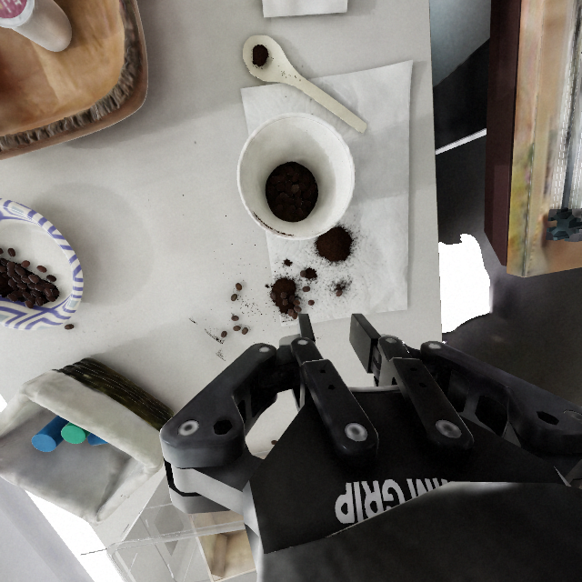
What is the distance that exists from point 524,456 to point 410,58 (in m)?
0.356

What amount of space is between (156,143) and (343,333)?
1.074ft

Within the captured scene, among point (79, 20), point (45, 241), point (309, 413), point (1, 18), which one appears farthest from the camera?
point (45, 241)

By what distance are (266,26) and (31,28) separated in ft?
0.663

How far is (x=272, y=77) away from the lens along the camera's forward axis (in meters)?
0.259

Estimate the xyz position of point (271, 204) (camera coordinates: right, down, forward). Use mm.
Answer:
(-22, -98, 282)

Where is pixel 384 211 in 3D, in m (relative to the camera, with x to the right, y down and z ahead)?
(0.114, -0.098, 0.305)

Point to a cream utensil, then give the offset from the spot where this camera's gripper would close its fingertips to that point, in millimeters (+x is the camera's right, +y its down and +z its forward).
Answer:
(255, 54), offset (-62, -263, 82)

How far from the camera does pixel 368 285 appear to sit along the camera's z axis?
1.093 ft

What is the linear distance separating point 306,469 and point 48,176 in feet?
1.306

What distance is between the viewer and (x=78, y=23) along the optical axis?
23.2cm

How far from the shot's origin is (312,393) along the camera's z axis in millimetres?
85

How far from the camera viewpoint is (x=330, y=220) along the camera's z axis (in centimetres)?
20.5

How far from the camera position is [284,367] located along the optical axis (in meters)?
0.114

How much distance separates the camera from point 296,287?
330mm

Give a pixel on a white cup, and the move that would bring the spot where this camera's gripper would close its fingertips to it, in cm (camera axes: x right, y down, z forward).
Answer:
[255,165], offset (-5.6, -13.4, 4.9)

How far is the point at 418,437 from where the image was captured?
0.072 m

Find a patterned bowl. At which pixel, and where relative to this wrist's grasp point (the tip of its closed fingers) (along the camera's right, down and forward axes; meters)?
(37, 250), offset (-0.336, -0.074, 0.137)

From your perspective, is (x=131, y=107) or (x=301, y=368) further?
(x=131, y=107)

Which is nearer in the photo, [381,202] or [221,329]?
[381,202]
